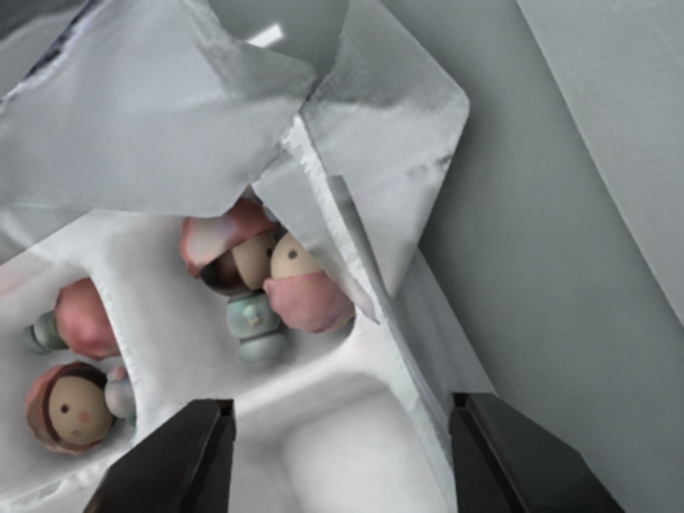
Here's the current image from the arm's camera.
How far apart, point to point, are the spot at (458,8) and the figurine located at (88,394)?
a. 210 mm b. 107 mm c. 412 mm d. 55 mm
b
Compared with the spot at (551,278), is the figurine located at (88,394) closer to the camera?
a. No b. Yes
a
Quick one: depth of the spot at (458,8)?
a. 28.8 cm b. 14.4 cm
b
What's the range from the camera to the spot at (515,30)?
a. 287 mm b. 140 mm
b
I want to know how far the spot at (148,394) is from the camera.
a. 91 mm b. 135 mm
b
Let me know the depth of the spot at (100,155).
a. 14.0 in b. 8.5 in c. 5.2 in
c
